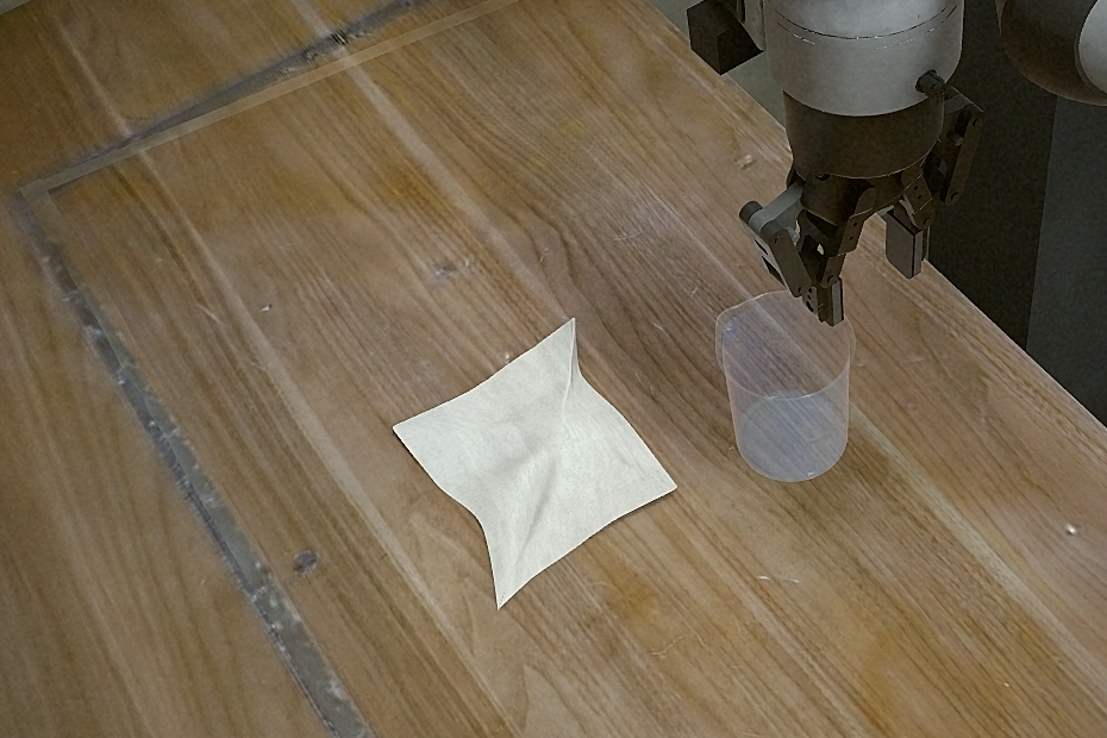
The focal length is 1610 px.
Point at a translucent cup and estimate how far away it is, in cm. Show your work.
Position in the image: (774, 381)
Endpoints: (727, 386), (848, 386)
Size in the image = 848 - 727 = 121 px
Actual size ≈ 6.9 cm
Depth = focal length · actual size / size in the image = 1610 · 6.9 / 121 = 91.8 cm
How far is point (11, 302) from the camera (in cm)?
114.6
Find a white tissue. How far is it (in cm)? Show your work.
Position in the image: (470, 437)
Endpoints: (464, 506), (619, 413)
Size in the image = √((619 - 464)² + (506 - 413)²) = 181 px
Actual size ≈ 11.4 cm
Depth = focal length · actual size / size in the image = 1610 · 11.4 / 181 = 101.4 cm
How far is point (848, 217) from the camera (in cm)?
78.8
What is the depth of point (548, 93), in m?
1.206
